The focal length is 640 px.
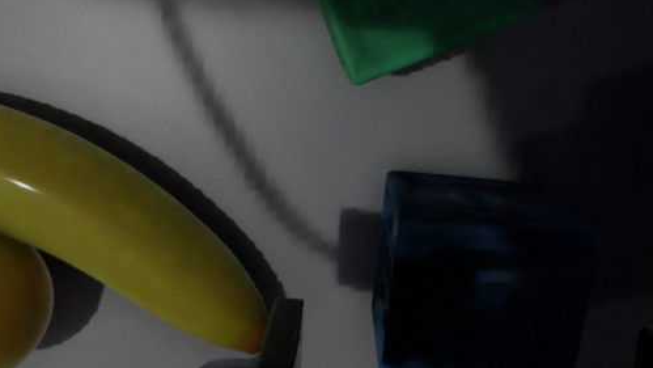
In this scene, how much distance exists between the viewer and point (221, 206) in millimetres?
235

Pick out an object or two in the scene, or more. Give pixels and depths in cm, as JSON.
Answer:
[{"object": "yellow banana", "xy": [124, 231], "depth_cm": 20.0}, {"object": "blue block", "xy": [463, 294], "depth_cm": 18.7}]

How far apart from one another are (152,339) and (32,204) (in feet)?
0.25

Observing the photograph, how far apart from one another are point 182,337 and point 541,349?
131 millimetres

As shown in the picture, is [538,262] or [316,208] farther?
[316,208]

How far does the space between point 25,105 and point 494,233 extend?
0.545 ft

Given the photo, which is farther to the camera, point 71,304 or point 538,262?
point 71,304

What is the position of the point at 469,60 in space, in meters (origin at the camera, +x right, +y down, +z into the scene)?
(0.049, -0.043, 0.223)

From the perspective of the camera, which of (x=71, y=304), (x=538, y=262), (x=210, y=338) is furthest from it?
(x=71, y=304)

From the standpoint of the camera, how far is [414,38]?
0.556 ft

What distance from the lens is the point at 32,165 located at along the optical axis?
0.20 m

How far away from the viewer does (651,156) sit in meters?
0.23

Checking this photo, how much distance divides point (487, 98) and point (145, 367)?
163 millimetres

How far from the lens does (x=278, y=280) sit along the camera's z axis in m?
0.24

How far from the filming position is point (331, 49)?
8.75 inches

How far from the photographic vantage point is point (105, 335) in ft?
0.81

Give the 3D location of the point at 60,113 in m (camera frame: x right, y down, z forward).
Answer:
(-0.095, -0.025, 0.227)

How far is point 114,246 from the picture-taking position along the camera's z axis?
0.20m
